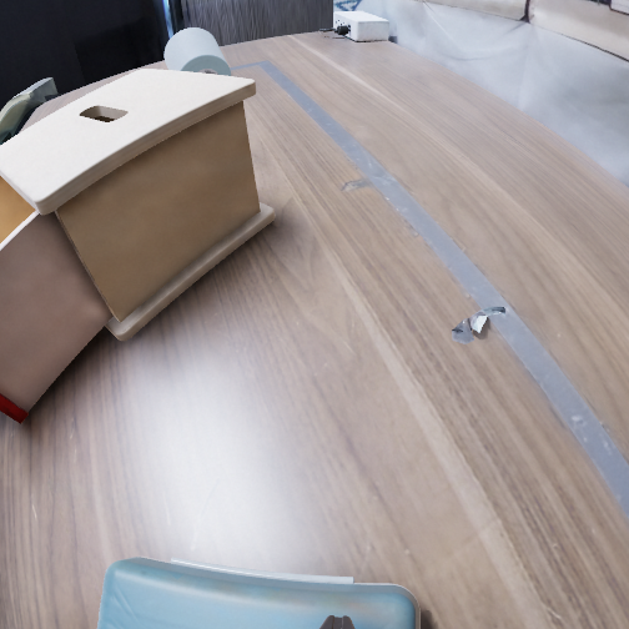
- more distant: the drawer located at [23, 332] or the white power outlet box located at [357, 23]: The white power outlet box
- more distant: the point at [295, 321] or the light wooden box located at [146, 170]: The point at [295, 321]
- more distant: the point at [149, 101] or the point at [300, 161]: The point at [300, 161]
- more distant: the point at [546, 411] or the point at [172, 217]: The point at [172, 217]
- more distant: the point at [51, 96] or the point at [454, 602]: The point at [51, 96]
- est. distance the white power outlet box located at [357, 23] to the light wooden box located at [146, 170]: 675 mm
